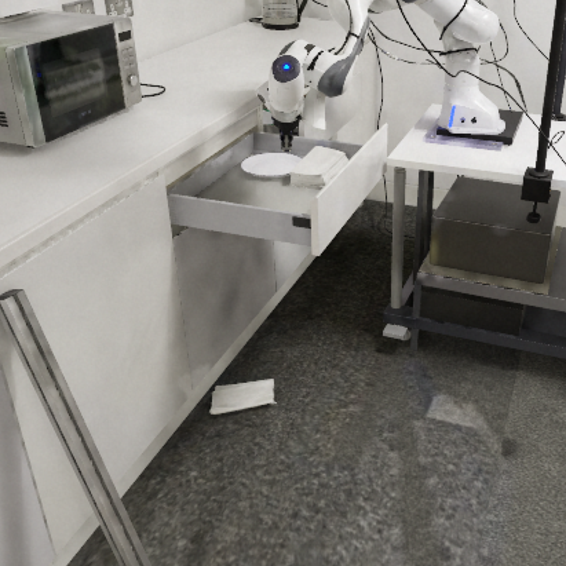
How much depth separates the drawer at pixel (292, 219) from the base door at pixel (205, 266)? Around 1.2 feet, I think.
Looking at this photo, what's the depth of the grey microwave at pixel (44, 80)? The camera is 5.8 feet from the grey microwave at pixel (44, 80).
Give the depth of the small white plate at pixel (256, 164) relative to the camera. Around 7.3 feet.
Give an estimate of the distance between the drawer at pixel (292, 219) and the grey microwave at pixel (44, 80). About 2.2 feet apart.
I'd like the distance from the camera to the surface at (349, 276). Roughly 9.8 feet from the viewpoint.
what's the real distance the base door at pixel (205, 266) to the small white plate at pixel (256, 164) Straight line: 1.2 feet.
Which is further into the scene, the surface at (379, 126) or the surface at (532, 32)? Looks like the surface at (379, 126).
Is the surface at (540, 21) more remote from the camera than the surface at (383, 554)? yes
